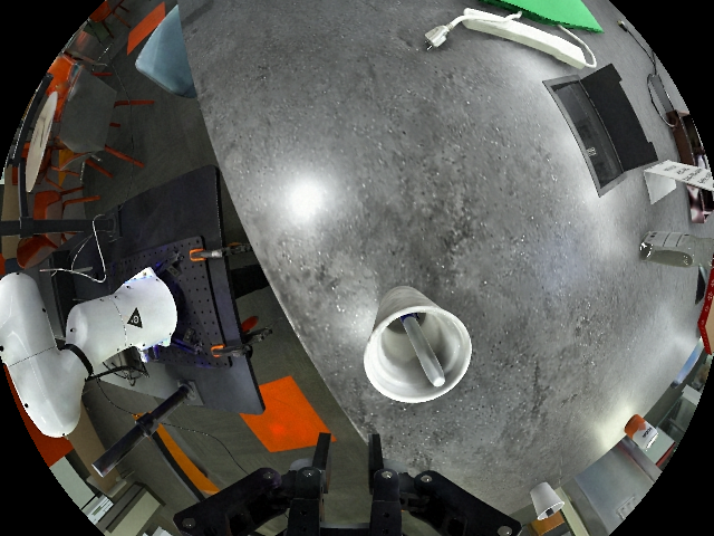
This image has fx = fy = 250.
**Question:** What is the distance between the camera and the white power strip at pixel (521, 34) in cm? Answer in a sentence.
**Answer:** The scene depth at the white power strip at pixel (521, 34) is 23.1 cm.

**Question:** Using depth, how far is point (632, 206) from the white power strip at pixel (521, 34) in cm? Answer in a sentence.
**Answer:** The distance from point (632, 206) to the white power strip at pixel (521, 34) is 38.8 cm.

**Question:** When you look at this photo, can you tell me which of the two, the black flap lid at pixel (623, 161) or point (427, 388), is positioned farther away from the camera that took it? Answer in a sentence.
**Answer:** For the black flap lid at pixel (623, 161) versus point (427, 388), the deeper object is the black flap lid at pixel (623, 161).

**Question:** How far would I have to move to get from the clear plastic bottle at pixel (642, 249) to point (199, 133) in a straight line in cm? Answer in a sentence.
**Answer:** The straight-line distance between the clear plastic bottle at pixel (642, 249) and point (199, 133) is 210.5 cm.

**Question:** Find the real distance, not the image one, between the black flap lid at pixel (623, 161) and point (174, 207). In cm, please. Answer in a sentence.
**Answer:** A straight line from the black flap lid at pixel (623, 161) to point (174, 207) would be 96.9 cm long.

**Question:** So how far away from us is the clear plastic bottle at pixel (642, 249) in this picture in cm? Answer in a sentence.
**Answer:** Measured from the camera, the clear plastic bottle at pixel (642, 249) is 27.4 cm away.

